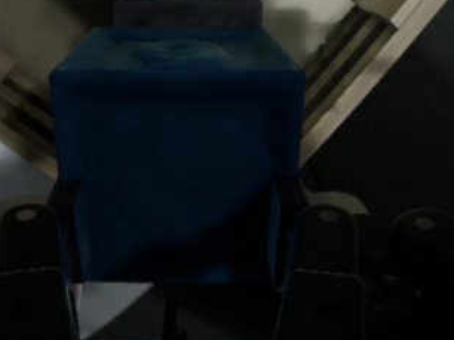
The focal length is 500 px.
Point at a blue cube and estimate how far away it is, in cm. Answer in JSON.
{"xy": [171, 195], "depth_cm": 11.1}
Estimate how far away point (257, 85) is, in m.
0.103
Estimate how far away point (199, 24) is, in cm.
18.1
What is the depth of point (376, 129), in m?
1.060
